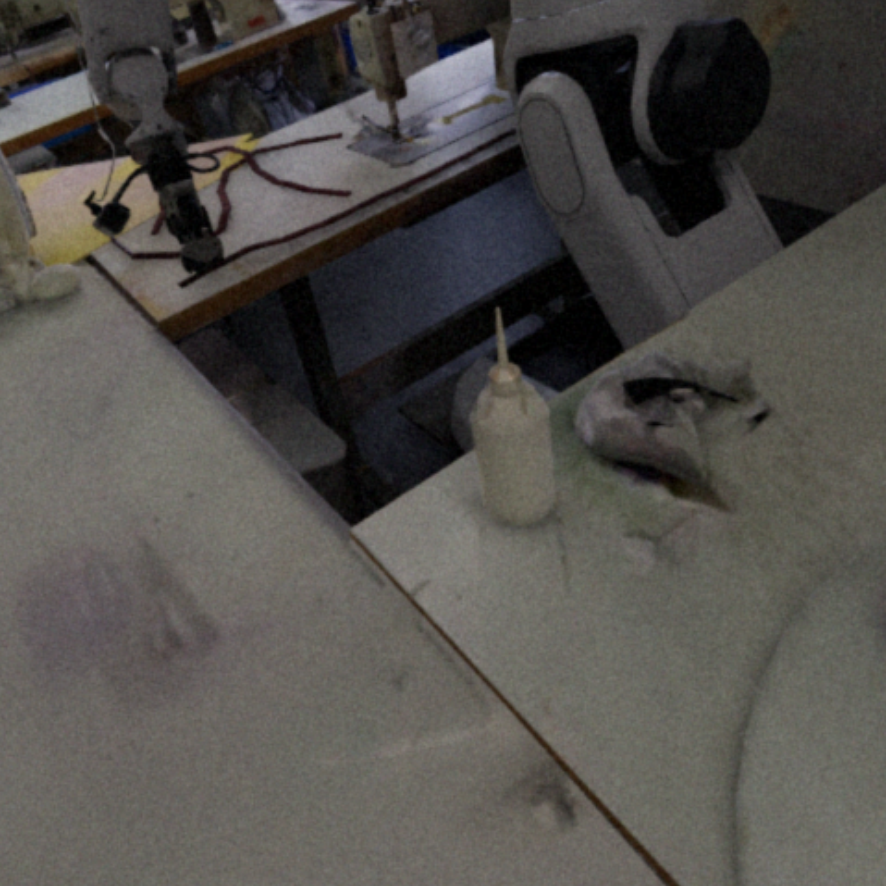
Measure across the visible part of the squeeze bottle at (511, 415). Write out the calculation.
Physical size ≈ 6.1 cm
Endpoints: (470, 419), (548, 413)
Size in the image = √((548 - 470)² + (419 - 413)²) = 78 px
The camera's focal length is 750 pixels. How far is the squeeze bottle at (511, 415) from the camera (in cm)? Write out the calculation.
Distance = focal length · physical size / size in the image = 750 · 6.1 / 78 = 58.7 cm
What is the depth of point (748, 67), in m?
0.88
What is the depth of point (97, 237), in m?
1.32
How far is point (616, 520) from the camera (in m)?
0.62
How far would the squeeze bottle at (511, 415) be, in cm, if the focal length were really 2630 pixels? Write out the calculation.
Distance = focal length · physical size / size in the image = 2630 · 6.1 / 78 = 205.7 cm
